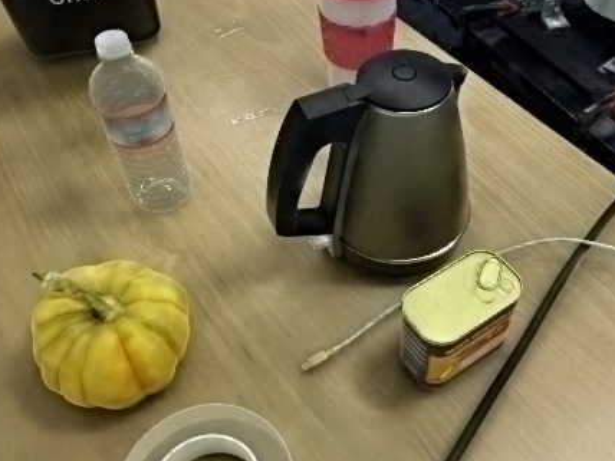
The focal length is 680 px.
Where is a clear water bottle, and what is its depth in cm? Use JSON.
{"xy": [158, 151], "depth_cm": 63.4}
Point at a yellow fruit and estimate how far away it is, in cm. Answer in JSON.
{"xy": [81, 325], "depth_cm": 53.2}
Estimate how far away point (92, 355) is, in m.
0.517
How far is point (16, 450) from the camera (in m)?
0.535
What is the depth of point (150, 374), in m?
0.529
